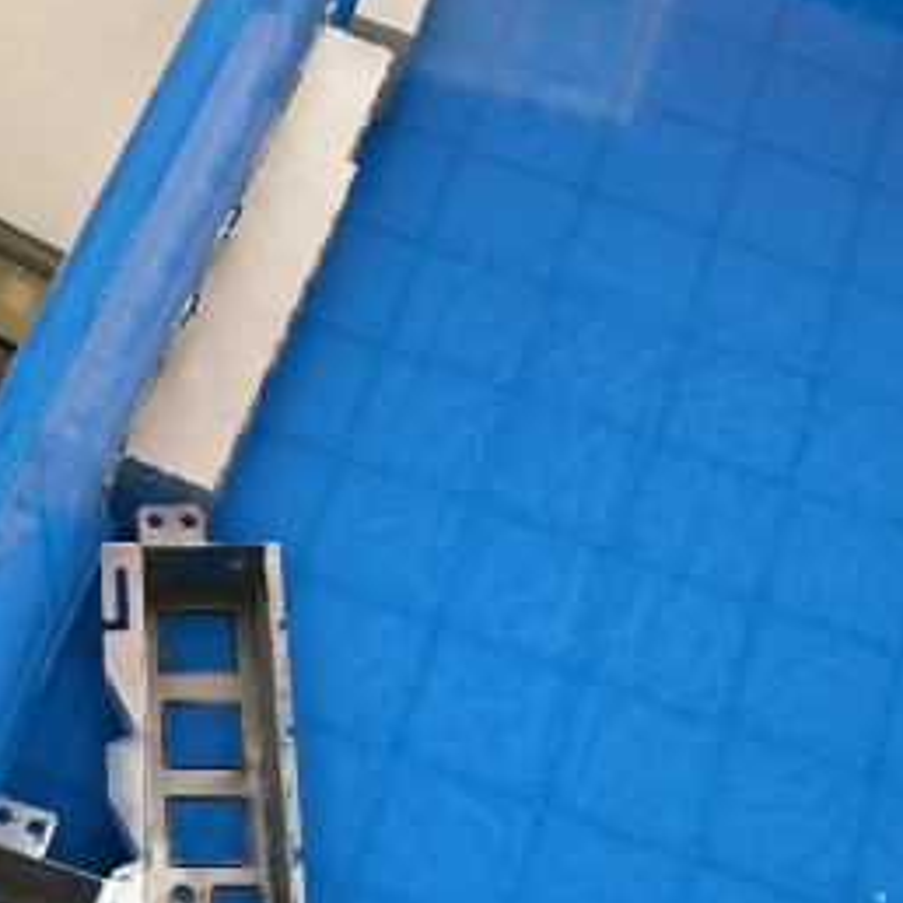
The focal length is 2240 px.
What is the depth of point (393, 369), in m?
0.490
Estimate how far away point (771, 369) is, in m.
0.504
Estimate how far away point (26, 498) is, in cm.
39.8
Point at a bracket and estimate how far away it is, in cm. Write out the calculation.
Location: (330, 92)
Edge pixels: (206, 257), (304, 300)
Span in the image = √((304 − 206)² + (300 − 257)²) = 107 px
Real span ≈ 2.3 cm
Distance from the camera = focal length × real span ÷ span in the image = 2240 × 2.3 ÷ 107 = 48.1 cm
